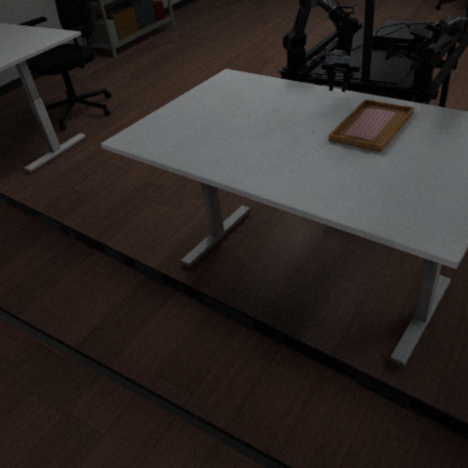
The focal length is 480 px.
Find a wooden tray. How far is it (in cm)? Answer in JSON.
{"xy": [372, 148], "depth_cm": 167.5}
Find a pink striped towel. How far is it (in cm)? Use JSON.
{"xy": [370, 124], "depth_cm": 180.0}
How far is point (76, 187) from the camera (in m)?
3.121
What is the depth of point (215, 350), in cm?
201.4
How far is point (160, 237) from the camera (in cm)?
263.4
